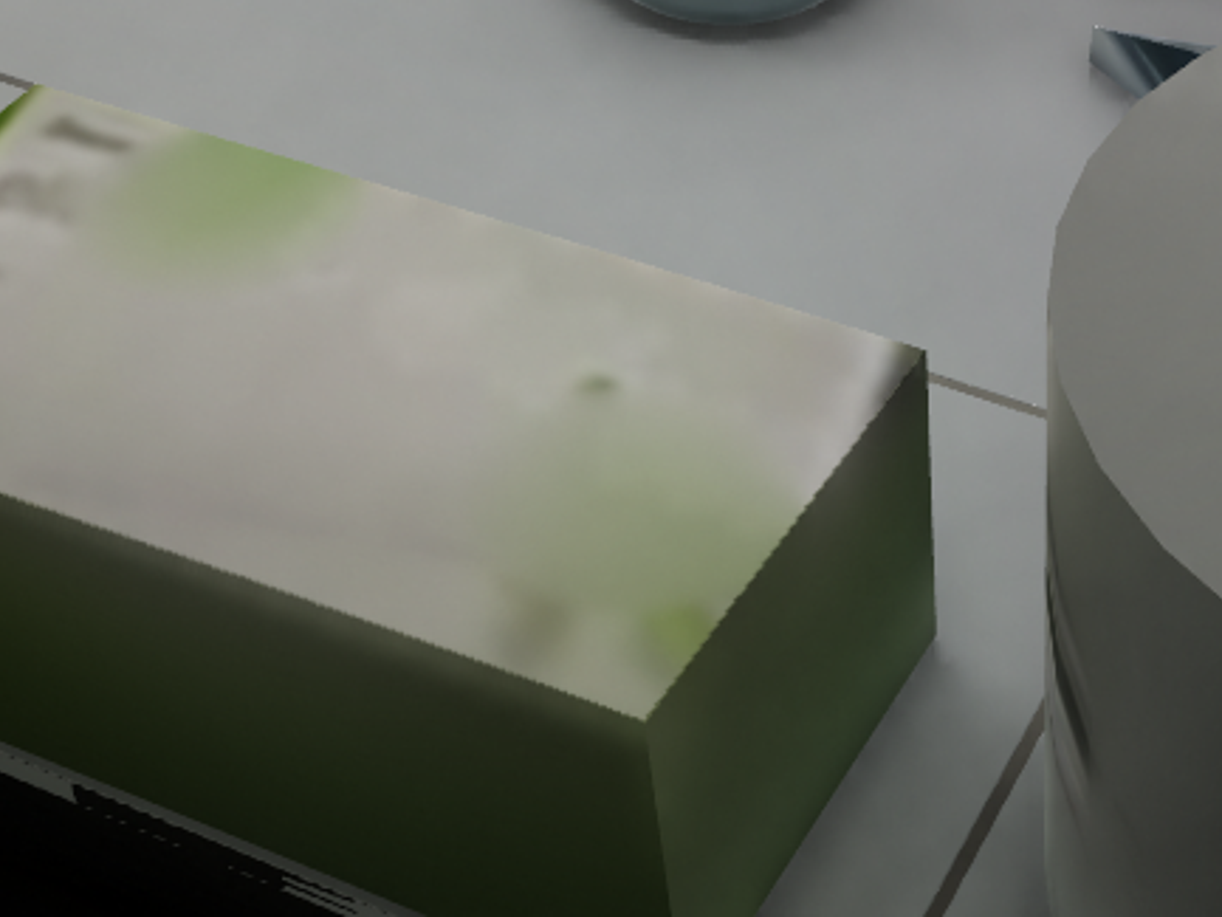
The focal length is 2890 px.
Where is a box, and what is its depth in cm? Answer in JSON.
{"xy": [396, 557], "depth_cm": 52.6}
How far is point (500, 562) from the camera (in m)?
0.525
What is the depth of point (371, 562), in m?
0.525
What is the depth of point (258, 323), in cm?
57.8
